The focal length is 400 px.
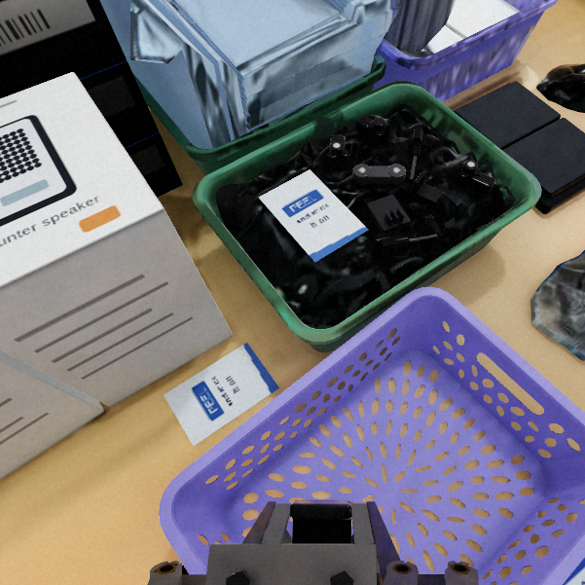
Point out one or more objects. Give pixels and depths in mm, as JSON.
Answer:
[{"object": "white device box", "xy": [106, 283], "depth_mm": 237}]

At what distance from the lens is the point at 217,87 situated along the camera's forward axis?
0.349 meters

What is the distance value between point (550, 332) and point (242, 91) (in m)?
0.323

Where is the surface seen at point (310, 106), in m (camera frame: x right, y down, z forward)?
(0.020, -0.164, 0.393)

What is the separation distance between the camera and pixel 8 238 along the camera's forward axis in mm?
221

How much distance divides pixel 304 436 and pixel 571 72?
20.04 inches

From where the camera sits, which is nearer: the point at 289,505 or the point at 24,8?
the point at 289,505

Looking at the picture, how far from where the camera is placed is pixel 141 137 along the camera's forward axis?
1.285ft

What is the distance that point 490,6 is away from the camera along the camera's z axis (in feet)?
1.566

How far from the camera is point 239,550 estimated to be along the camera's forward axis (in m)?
0.061

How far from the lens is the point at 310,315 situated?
296mm

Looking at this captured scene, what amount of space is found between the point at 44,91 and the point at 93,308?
0.137 metres

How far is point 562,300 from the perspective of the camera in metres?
0.318

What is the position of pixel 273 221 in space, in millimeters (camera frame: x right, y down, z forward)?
(-13, -52, 331)

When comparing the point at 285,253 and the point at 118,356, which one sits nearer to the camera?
the point at 118,356

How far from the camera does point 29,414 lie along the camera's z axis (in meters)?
0.278

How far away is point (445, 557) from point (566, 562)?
8.0 cm

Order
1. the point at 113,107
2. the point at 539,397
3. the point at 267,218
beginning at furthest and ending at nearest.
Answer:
the point at 113,107, the point at 267,218, the point at 539,397
